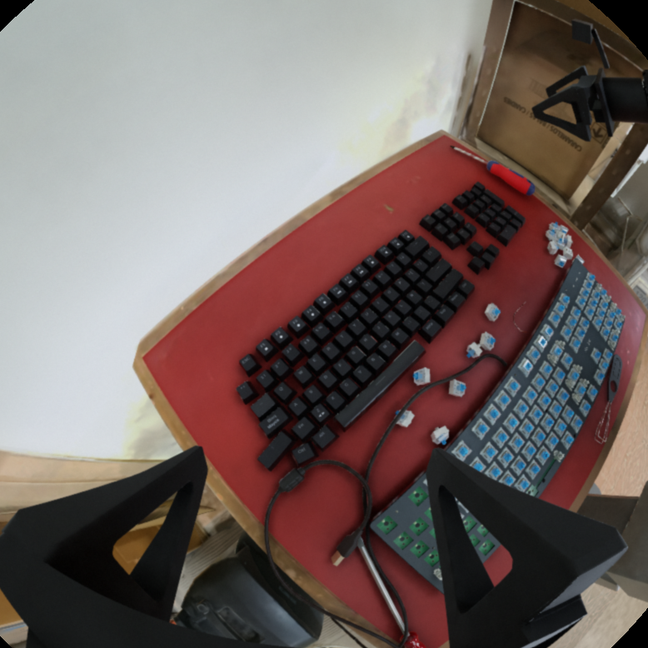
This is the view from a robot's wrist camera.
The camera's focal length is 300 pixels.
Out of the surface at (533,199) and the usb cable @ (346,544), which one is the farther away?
surface at (533,199)

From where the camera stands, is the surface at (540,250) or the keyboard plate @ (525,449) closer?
keyboard plate @ (525,449)

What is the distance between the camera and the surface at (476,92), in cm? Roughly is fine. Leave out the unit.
43

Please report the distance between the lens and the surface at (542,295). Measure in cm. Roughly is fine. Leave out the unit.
32

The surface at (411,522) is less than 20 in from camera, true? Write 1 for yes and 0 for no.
1

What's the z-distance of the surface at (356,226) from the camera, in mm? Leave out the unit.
367

